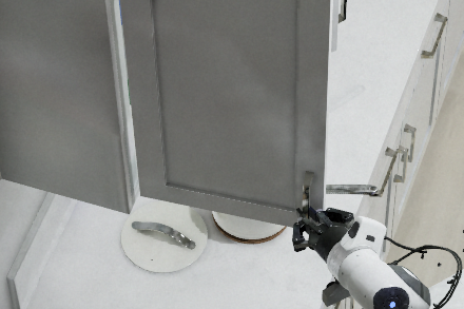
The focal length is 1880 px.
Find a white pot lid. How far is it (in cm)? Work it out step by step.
Location: (184, 242)
Edges: (122, 228), (205, 246)
Size in pixels = √((205 - 122)² + (246 - 228)²) = 85 px
Physical size ≈ 20.2 cm
Distance from the camera = focal length · physical size / size in pixels = 1880 · 20.2 / 85 = 446.8 cm
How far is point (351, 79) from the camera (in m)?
4.628
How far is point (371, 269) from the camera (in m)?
3.413
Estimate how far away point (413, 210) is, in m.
5.540
